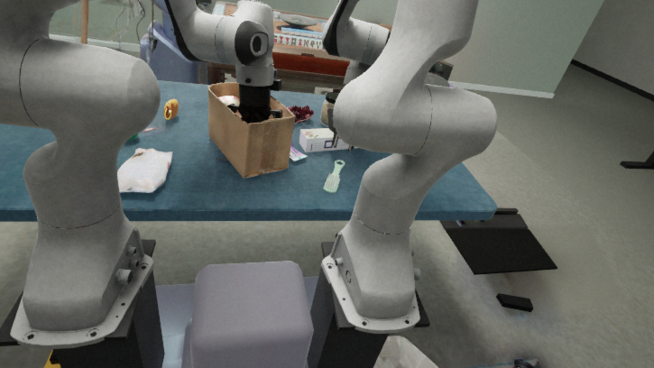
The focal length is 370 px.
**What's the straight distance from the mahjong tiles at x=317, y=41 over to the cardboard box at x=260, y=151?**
4.2 feet

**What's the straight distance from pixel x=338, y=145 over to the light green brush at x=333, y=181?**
0.6 feet

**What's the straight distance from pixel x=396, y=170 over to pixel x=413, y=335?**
3.8 feet

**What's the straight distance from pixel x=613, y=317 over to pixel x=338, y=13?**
6.5 feet

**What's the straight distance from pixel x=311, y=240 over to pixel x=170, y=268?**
2.2 feet

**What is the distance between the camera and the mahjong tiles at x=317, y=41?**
6.5 feet

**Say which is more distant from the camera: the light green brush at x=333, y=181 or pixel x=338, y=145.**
pixel x=338, y=145

